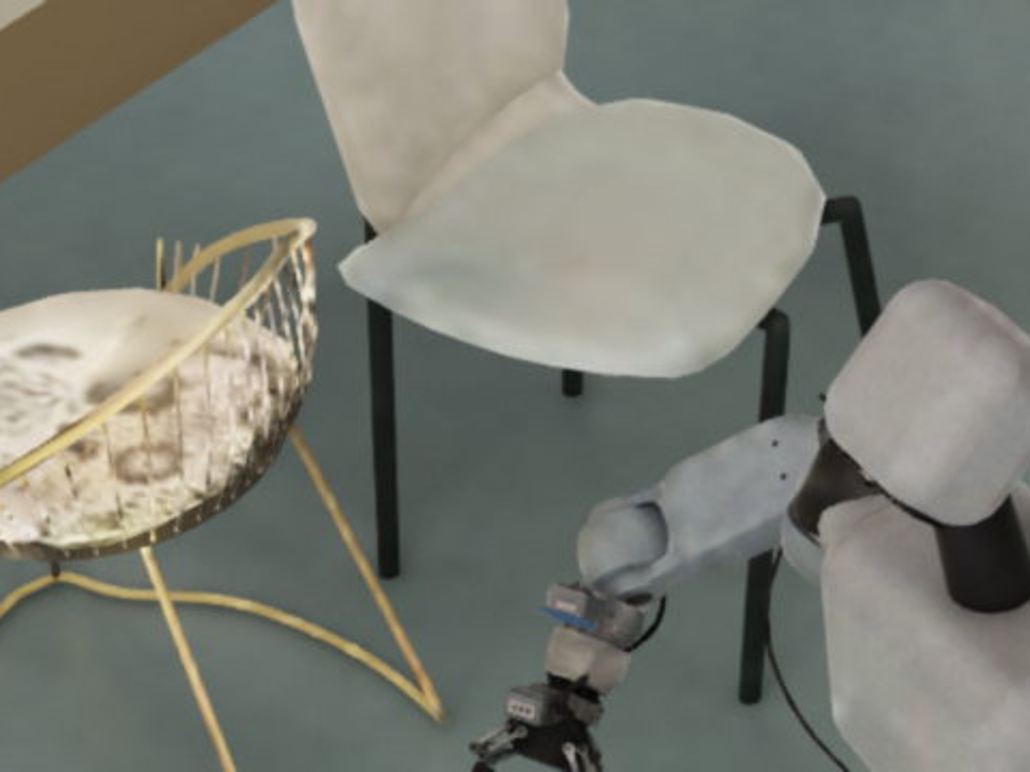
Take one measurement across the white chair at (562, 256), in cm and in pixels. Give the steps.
Physical size ≈ 52.7 cm
Opposite edges: (352, 288), (862, 211)
Size in pixels = √((862 − 352)² + (288 − 211)²) = 516 px
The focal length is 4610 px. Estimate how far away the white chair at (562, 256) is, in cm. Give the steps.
Distance = focal length × physical size ÷ size in pixels = 4610 × 52.7 ÷ 516 = 470.8 cm
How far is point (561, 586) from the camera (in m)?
4.254
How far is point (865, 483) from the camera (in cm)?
378.0
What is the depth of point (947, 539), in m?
3.579
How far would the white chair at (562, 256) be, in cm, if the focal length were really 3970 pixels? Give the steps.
Distance = focal length × physical size ÷ size in pixels = 3970 × 52.7 ÷ 516 = 405.5 cm
